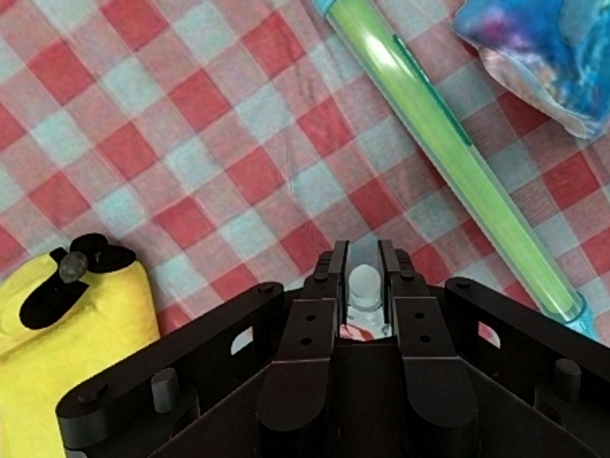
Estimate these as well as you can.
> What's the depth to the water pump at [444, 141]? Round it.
Close to 16 centimetres.
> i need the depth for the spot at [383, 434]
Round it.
Its depth is about 6 centimetres.
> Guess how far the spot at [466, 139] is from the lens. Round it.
16 centimetres or so.
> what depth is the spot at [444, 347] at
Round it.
Roughly 7 centimetres.
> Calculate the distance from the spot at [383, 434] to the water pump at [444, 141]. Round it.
Just about 15 centimetres.
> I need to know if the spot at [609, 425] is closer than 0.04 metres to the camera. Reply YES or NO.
NO
